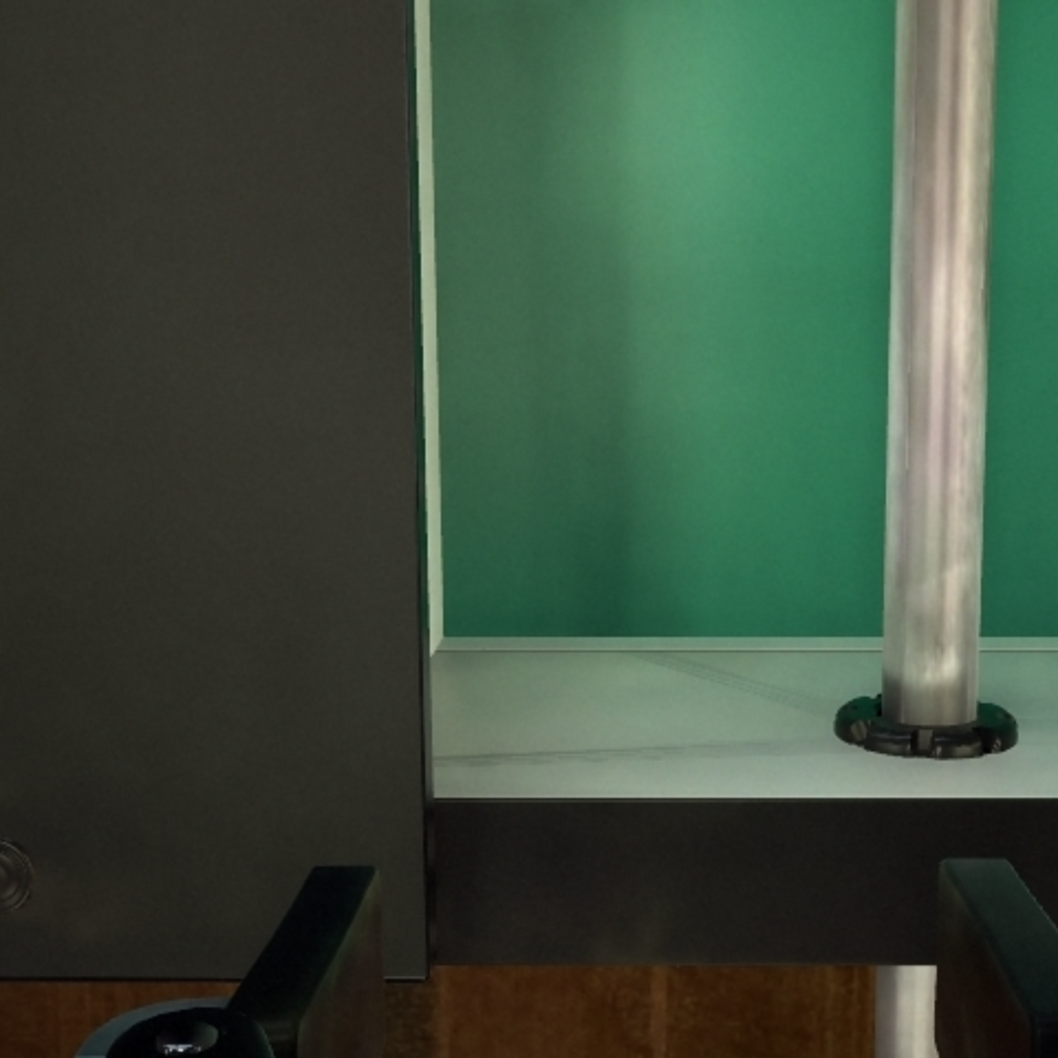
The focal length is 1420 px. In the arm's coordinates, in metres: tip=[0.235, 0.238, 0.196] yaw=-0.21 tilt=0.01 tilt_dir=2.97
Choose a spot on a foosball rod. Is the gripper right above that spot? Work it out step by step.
Foosball rod: pixel (942, 320)
Spot straight below the gripper: (659, 650)
Error right in the image ≈ 0.044 m
Error up in the image ≈ 0.068 m
Image right, in the arm's axes = (cos(yaw), sin(yaw)) = (cos(-0.21), sin(-0.21)) = (0.978, -0.208)
Image up, in the arm's axes = (-sin(yaw), cos(yaw)) = (0.208, 0.978)
Move = error right × image right + error up × image up = 0.044 × (0.978, -0.208) + 0.068 × (0.208, 0.978) = (0.057, 0.057) m
New position = tip + move = (0.235, 0.238) + (0.057, 0.057) = (0.292, 0.295) m
Distance to move = √(0.057² + 0.057²) = 0.081 m
Lined up (within 0.02 m)? 0.081 ≥ 0.02, so no
